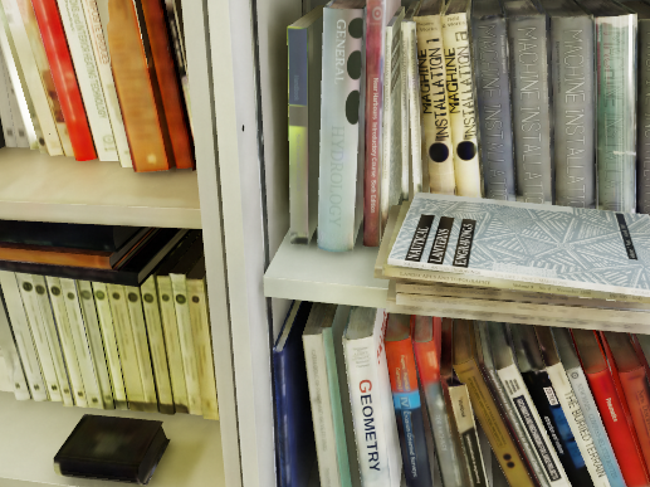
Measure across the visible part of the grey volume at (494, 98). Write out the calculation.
True size ≈ 3.6 cm
Edges: (476, 100), (510, 97)
Size in pixels = √((510 − 476)² + (100 − 97)²) = 34 px
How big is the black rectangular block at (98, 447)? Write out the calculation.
True size ≈ 12.9 cm
Edges: (63, 444), (163, 454)
Size in pixels = √((163 − 63)² + (454 − 444)²) = 100 px
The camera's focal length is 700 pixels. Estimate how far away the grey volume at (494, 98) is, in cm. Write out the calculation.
Distance = focal length × true size ÷ size in pixels = 700 × 3.6 ÷ 34 = 74.1 cm
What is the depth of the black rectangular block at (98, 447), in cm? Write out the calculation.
Distance = focal length × true size ÷ size in pixels = 700 × 12.9 ÷ 100 = 90.3 cm
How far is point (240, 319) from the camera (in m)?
0.709
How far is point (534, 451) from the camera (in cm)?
89.2
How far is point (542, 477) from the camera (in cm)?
90.4
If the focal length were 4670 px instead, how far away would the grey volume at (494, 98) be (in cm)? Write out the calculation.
Distance = focal length × true size ÷ size in pixels = 4670 × 3.6 ÷ 34 = 494.5 cm
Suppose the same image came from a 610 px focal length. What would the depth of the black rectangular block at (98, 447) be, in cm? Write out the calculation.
Distance = focal length × true size ÷ size in pixels = 610 × 12.9 ÷ 100 = 78.7 cm
